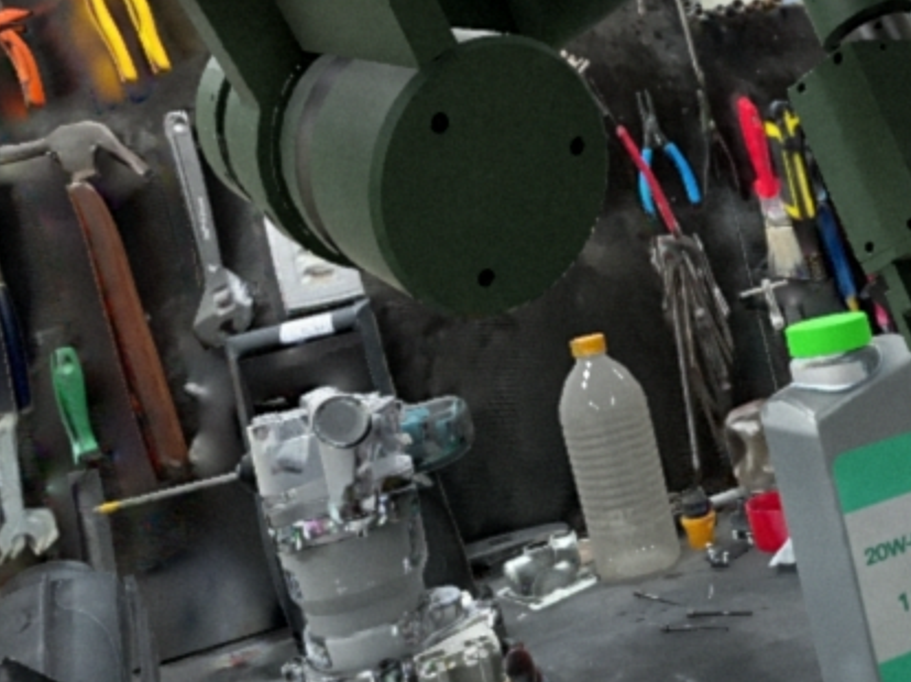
1. How long would the translucent bottle at x=621, y=509 be if I held it up to a ruler? Answer in a sentence.
From one end to the other, the translucent bottle at x=621, y=509 is roughly 19.9 cm.
2. Is the translucent bottle at x=621, y=509 more than 4 cm in width? (yes/no)
Yes.
3. The translucent bottle at x=621, y=509 or the grey oil bottle at x=894, y=540: which one is nearer the camera? Answer in a sentence.
Of the grey oil bottle at x=894, y=540 and the translucent bottle at x=621, y=509, the one nearer the lens is the grey oil bottle.
